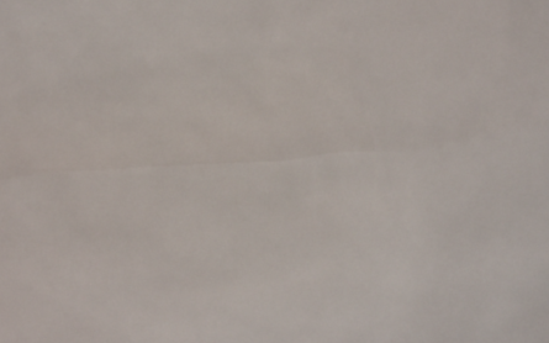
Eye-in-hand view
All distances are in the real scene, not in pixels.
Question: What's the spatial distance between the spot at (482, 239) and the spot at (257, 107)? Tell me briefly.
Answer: ~4.6 centimeters

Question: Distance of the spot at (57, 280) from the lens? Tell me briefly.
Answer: Roughly 22.3 centimeters from the viewpoint.

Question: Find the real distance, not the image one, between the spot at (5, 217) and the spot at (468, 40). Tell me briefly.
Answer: I'd say 8.5 centimeters.

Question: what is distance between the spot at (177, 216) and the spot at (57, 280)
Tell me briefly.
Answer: Roughly 2.2 centimeters in a straight line.

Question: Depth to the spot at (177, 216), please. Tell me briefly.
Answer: 23.3 centimeters or so.

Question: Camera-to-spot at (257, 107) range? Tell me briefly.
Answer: Depth: 25.3 centimeters.

